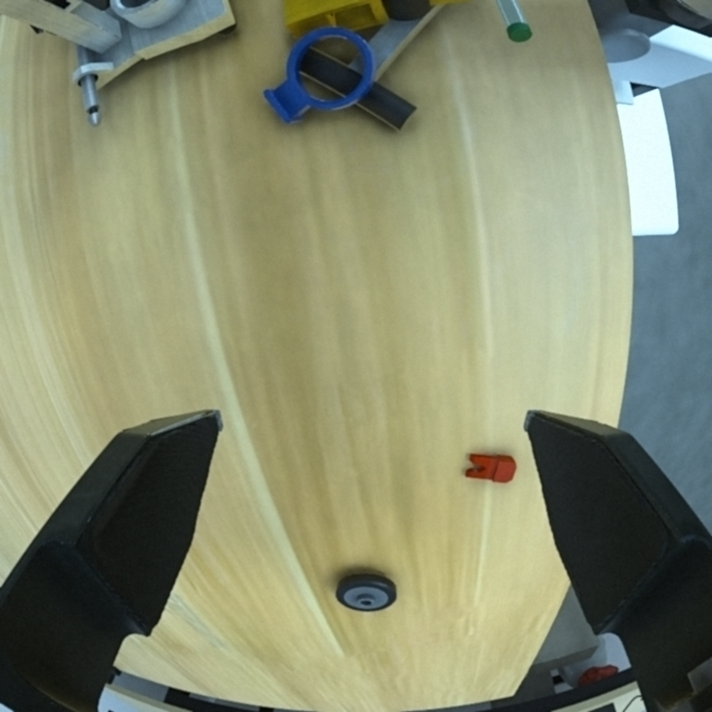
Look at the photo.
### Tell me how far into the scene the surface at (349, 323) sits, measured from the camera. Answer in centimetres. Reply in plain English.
The range from the camera to the surface at (349, 323) is 18.3 centimetres.

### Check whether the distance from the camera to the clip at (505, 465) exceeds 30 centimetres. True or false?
False.

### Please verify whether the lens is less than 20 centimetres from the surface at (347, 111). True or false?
True.

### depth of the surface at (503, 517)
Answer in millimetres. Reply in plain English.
The camera is separated from the surface at (503, 517) by 225 millimetres.

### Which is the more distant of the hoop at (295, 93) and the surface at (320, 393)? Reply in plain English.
Of the hoop at (295, 93) and the surface at (320, 393), the more distant from the viewpoint is the surface at (320, 393).

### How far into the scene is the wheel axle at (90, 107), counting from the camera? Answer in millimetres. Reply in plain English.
Seen from the camera, the wheel axle at (90, 107) lies at a depth of 120 millimetres.

